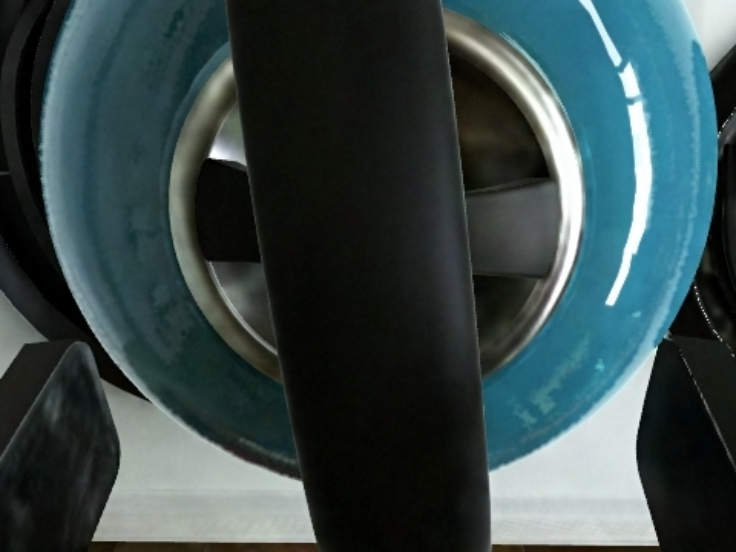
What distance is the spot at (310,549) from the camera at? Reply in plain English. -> Depth: 74.0 cm.
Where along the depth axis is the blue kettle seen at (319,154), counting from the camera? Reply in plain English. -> Approximately 8.7 cm.
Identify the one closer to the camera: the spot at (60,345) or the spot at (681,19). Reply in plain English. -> That's the spot at (60,345).
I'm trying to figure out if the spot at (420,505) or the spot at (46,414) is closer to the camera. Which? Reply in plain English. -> Looks like the spot at (46,414).
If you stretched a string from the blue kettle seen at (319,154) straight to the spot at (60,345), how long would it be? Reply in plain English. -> It comes to 3.7 cm.
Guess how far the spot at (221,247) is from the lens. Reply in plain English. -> 16.2 cm from the camera.
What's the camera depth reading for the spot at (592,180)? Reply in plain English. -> 16.3 cm.
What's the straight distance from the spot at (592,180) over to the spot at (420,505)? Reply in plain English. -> It comes to 9.3 cm.
